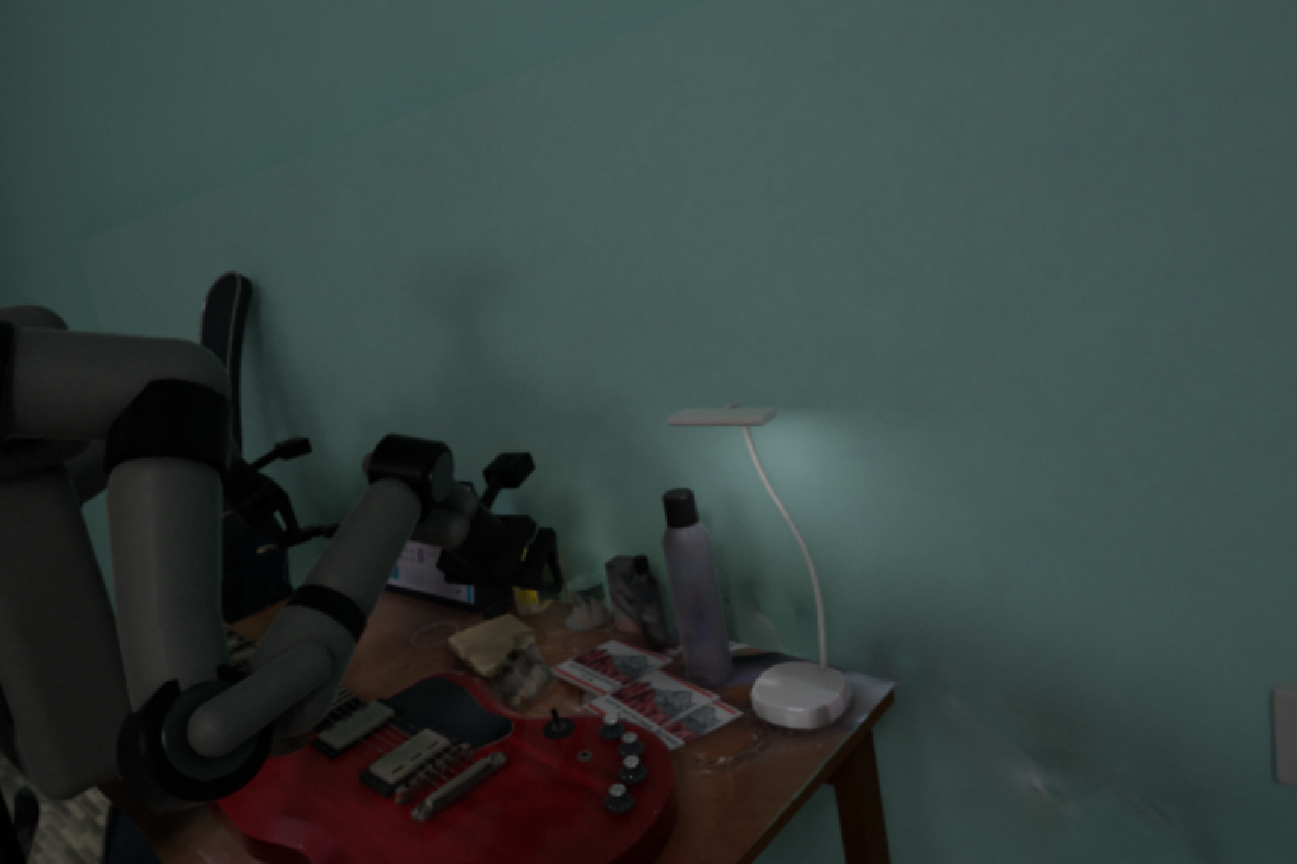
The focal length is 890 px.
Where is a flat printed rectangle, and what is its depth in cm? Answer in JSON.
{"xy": [664, 698], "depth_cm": 94.8}
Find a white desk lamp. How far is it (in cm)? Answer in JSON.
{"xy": [815, 696], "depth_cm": 86.5}
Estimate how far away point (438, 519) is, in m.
0.854
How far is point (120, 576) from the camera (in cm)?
61.6
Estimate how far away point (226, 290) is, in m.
1.623
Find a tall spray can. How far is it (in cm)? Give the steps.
Location: (685, 560)
Opposite edges: (677, 488), (712, 686)
Span in pixels = sqrt((712 - 677)^2 + (686 - 488)^2) = 201 px
Real span ≈ 22.1 cm
Depth = focal length * real span / span in pixels = 890 * 22.1 / 201 = 97.9 cm
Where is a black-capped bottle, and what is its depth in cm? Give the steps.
Location: (655, 635)
Opposite edges: (639, 555), (658, 645)
Span in pixels = sqrt((658 - 639)^2 + (645 - 555)^2) = 92 px
Real span ≈ 11.3 cm
Depth = focal length * real span / span in pixels = 890 * 11.3 / 92 = 109.3 cm
